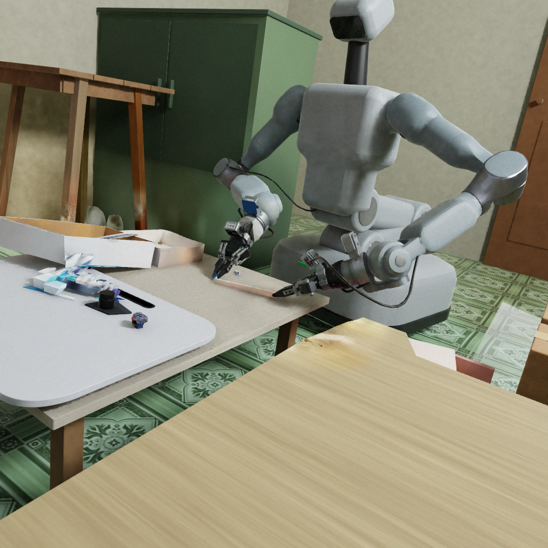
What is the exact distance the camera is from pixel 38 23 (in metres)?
2.114

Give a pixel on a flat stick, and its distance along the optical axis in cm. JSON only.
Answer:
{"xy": [251, 290], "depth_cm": 121.3}

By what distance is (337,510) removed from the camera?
1.598ft

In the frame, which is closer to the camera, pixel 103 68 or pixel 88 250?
pixel 88 250

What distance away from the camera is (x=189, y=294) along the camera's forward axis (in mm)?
1148

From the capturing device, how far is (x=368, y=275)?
1072mm

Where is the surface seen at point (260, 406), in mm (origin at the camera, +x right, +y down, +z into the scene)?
(-18, 180, 643)

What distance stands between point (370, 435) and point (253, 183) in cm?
105.4

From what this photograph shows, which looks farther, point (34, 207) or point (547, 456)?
point (34, 207)

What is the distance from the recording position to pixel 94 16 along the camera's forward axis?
2.321 metres

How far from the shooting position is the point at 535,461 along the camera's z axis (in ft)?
2.019

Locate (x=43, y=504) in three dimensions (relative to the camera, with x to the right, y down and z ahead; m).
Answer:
(-0.215, 0.215, 0.442)

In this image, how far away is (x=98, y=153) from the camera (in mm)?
2498

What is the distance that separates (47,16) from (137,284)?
66.26 inches

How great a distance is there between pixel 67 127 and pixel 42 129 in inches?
5.26

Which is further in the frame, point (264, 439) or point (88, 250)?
point (88, 250)

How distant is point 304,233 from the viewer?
124.43 inches

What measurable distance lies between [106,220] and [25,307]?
176.3 cm
